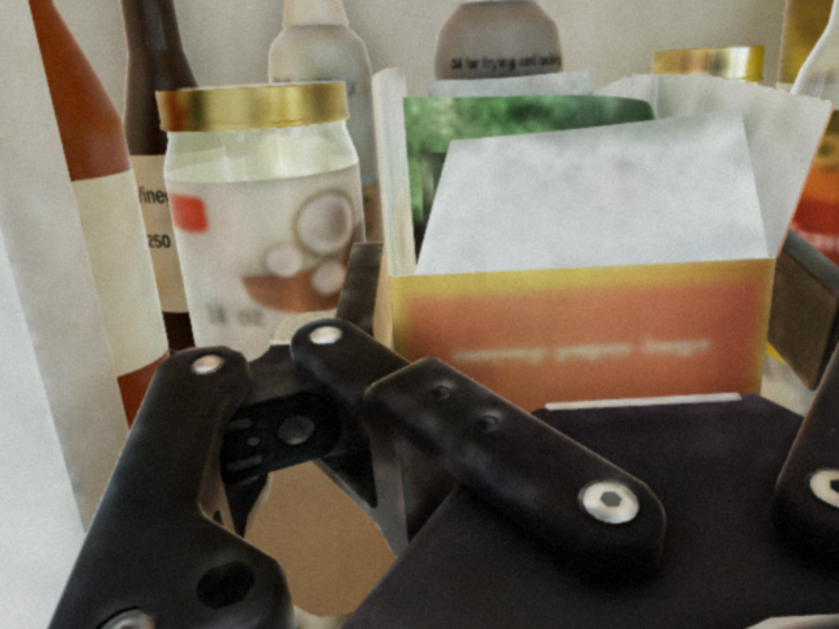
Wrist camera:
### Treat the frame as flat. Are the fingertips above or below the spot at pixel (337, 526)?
In the frame, the fingertips are above the spot at pixel (337, 526).

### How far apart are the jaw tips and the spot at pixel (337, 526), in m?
About 0.117 m.

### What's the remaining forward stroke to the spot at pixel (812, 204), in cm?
Close to 6.0 cm.

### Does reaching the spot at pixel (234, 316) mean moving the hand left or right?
For the spot at pixel (234, 316), it's left.

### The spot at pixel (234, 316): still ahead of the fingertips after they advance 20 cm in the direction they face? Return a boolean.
false

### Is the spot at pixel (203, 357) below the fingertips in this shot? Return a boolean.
True.

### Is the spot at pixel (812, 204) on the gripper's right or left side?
Right!

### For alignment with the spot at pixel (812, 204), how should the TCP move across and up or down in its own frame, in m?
It's 0.102 m to the right and 0.011 m down in the gripper's frame.

